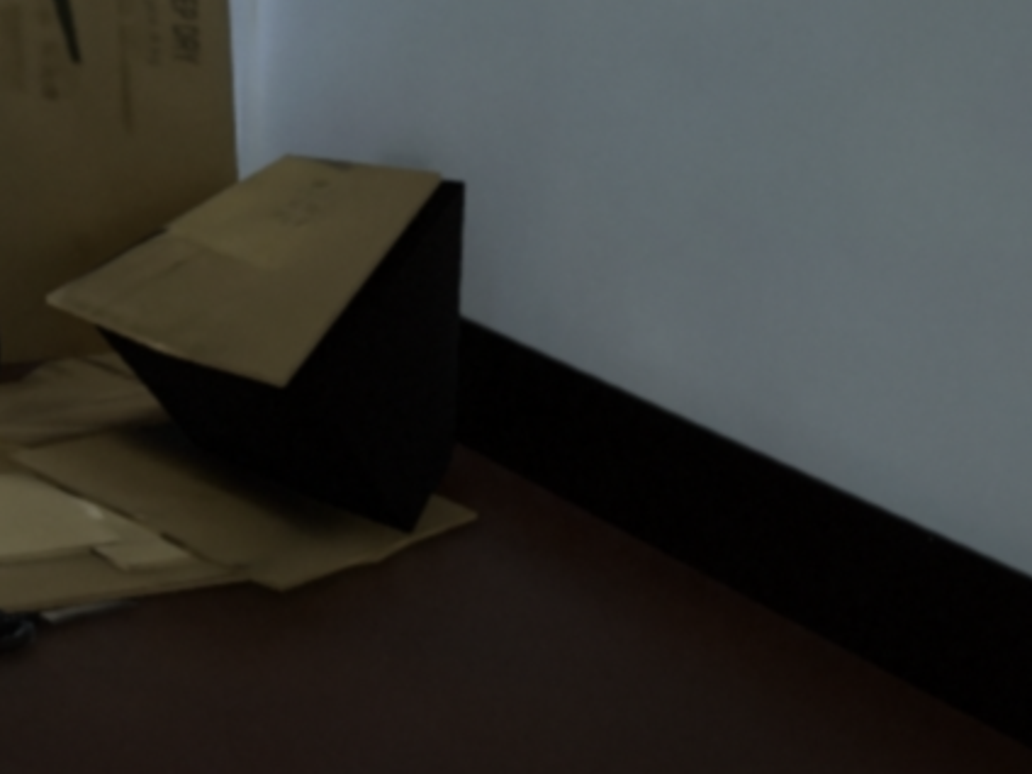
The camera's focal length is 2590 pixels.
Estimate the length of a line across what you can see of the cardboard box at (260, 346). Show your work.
True span: about 31.2 cm
Opposite edges: (219, 457), (330, 160)
Apparent span = sqrt((330 - 219)^2 + (457 - 160)^2) = 317 px
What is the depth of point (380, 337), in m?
2.272
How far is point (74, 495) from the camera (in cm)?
236.3
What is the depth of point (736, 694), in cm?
198.3
